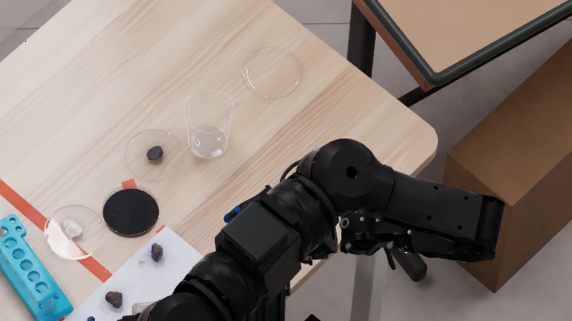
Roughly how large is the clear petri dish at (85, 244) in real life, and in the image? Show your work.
True span ≈ 9.2 cm
Opposite edges: (43, 232), (104, 232)
Span in pixels = 104 - 43 = 61 px
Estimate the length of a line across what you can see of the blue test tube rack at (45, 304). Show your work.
True span ≈ 5.8 cm
Opposite edges: (8, 282), (41, 262)
Span in pixels = √((41 - 8)² + (282 - 262)²) = 39 px
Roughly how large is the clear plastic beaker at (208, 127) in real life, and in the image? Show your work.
True span ≈ 11.3 cm
Opposite edges: (208, 89), (208, 159)
Span in pixels = 159 - 89 = 70 px
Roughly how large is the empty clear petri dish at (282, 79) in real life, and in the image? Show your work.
True span ≈ 9.6 cm
Opposite edges: (240, 73), (302, 73)
Span in pixels = 302 - 240 = 62 px
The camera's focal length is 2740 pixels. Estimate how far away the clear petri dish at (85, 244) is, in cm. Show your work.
Distance from the camera = focal length · true span / span in pixels = 2740 · 9.2 / 61 = 413.2 cm
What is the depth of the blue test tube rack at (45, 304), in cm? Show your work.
Distance from the camera = focal length · true span / span in pixels = 2740 · 5.8 / 39 = 407.5 cm
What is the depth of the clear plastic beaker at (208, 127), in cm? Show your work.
Distance from the camera = focal length · true span / span in pixels = 2740 · 11.3 / 70 = 442.3 cm
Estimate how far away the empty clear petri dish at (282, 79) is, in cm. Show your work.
Distance from the camera = focal length · true span / span in pixels = 2740 · 9.6 / 62 = 424.3 cm
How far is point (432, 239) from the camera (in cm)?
379.8
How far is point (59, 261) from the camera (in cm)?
413.9
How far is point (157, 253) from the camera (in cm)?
413.2
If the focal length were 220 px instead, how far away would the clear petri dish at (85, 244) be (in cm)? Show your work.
Distance from the camera = focal length · true span / span in pixels = 220 · 9.2 / 61 = 33.2 cm
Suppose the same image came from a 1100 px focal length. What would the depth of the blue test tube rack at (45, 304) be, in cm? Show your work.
Distance from the camera = focal length · true span / span in pixels = 1100 · 5.8 / 39 = 163.6 cm
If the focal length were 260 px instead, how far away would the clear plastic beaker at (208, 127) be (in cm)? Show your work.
Distance from the camera = focal length · true span / span in pixels = 260 · 11.3 / 70 = 42.0 cm
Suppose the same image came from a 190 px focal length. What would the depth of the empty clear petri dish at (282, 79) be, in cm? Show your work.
Distance from the camera = focal length · true span / span in pixels = 190 · 9.6 / 62 = 29.4 cm
